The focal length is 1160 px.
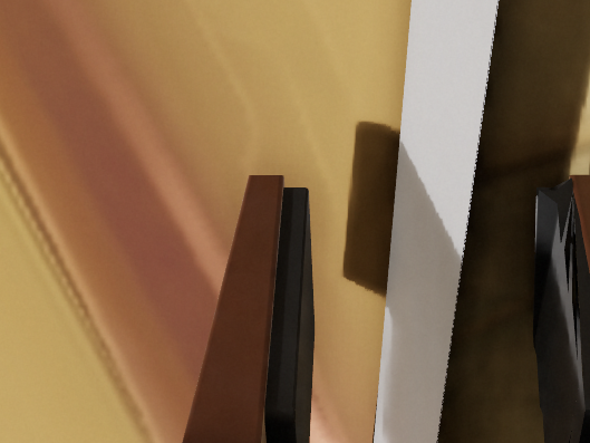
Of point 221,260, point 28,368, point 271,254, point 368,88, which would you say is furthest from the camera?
point 28,368

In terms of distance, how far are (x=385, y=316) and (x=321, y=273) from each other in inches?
0.44

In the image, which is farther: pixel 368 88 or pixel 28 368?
pixel 28 368

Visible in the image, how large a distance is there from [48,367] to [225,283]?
3.40 inches

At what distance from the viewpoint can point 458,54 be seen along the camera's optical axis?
0.421 ft

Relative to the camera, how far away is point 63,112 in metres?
0.172

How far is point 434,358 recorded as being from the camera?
0.497 ft

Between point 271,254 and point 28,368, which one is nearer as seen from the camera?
point 271,254

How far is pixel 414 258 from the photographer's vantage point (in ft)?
0.502

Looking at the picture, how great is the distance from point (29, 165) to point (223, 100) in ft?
0.121

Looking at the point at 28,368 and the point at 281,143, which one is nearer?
the point at 281,143

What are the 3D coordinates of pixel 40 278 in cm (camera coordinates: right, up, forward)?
(-4.1, -0.9, 19.2)

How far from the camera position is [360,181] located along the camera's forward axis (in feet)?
0.523

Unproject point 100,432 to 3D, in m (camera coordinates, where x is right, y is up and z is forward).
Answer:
(-0.034, -0.037, 0.208)

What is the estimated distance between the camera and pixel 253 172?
165mm

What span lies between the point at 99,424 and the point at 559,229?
104 millimetres

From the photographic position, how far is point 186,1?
15.4 cm

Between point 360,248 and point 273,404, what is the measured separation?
5.4 cm

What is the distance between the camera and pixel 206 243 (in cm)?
17.6

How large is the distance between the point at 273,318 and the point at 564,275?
3.3cm

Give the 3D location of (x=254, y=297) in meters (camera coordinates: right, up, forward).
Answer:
(-0.004, -0.008, 0.125)

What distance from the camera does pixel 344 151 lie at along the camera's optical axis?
0.518 ft

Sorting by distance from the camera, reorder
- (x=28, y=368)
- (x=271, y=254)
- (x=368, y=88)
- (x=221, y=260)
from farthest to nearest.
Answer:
1. (x=28, y=368)
2. (x=221, y=260)
3. (x=368, y=88)
4. (x=271, y=254)
